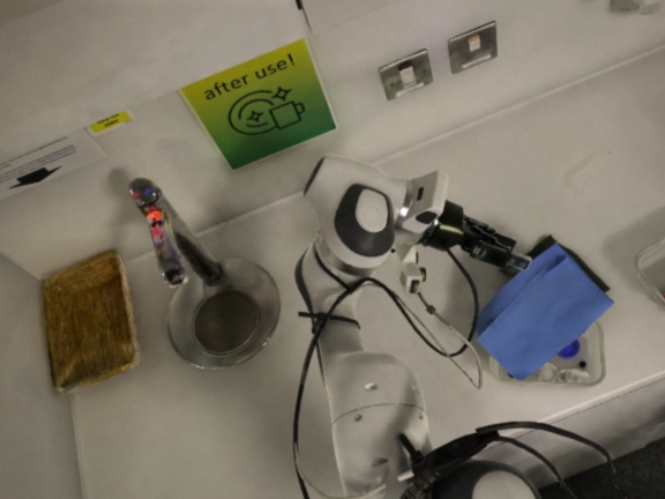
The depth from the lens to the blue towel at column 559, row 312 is 1.1 m.
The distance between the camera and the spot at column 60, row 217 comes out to 1.2 m.
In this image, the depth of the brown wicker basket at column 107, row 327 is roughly 1.3 m.
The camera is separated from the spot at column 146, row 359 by 1.3 m.
